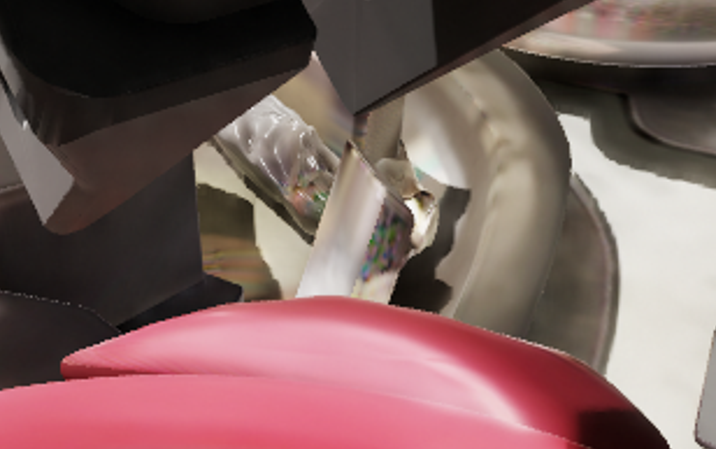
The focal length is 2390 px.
- Is the spot at 177,308 less than 6 inches out from the lens? Write 1 for yes and 0 for no.
- 0
- the depth at the spot at 184,296? (Unit: inches) A rough figure will do. Answer in a sentence.
- Seen from the camera, the spot at 184,296 lies at a depth of 15 inches.
- What's the depth of the spot at 328,143 in this frame? (Unit: inches) A rough figure will do. Answer in a sentence.
- The camera sees the spot at 328,143 at a depth of 16 inches.
- What's the distance from my viewpoint to the spot at 82,345? (Unit: inches) A rough figure will do. Answer in a sentence.
- The distance between the lens and the spot at 82,345 is 14 inches.
